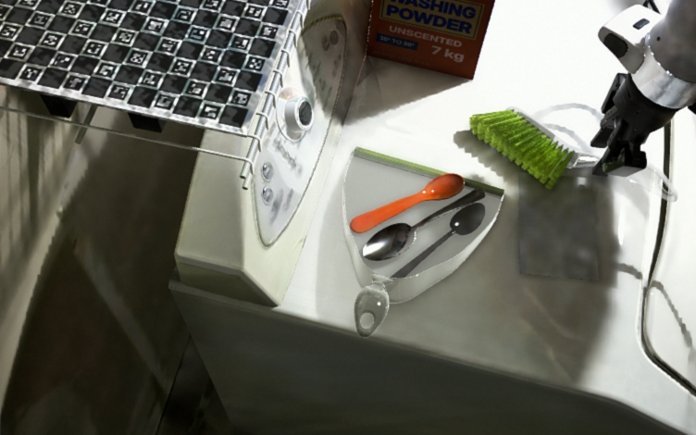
The scene depth at the dustpan located at x=374, y=191 is 1.037 m.
The scene depth at the paper slip located at x=553, y=240 is 1.009 m.
The scene depth at the orange utensil located at x=454, y=181 is 1.042 m.
The scene depth at the green brush located at x=504, y=131 is 1.056 m.
The scene depth at the surface at x=309, y=84 is 1.011 m.
The scene depth at the dark grey spoon located at x=458, y=223 is 1.014 m.
In camera coordinates, the surface at x=615, y=26 has a depth of 0.878 m.
The paper slip located at x=553, y=240 lies at a distance from the dark grey spoon located at x=458, y=223 of about 0.123 m.
